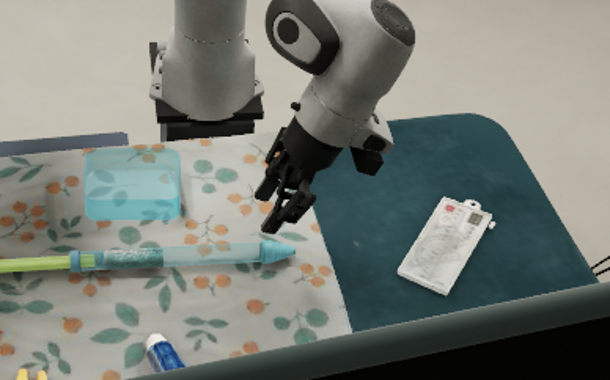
- distance camera to the blue green toy tube seen at (244,252) (feet): 5.3
- more remote of the spot at pixel (602,355) and the clear blue plastic box seen at (132,189): clear blue plastic box seen at (132,189)
- nearer item, the spot at pixel (293,220) vs the spot at pixel (477,328): spot at pixel (477,328)
- distance from camera to the flat white rectangular package seen at (431,270) (feet): 5.4
- camera-nearest of the spot at pixel (260,346) and the spot at pixel (373,182): spot at pixel (260,346)
- distance camera to the spot at pixel (538,283) (feet): 5.4
- the spot at pixel (378,321) distance from viewpoint (feet): 5.1
- the spot at pixel (378,321) ↔ the blue green toy tube seen at (244,252) distance (feet): 0.7
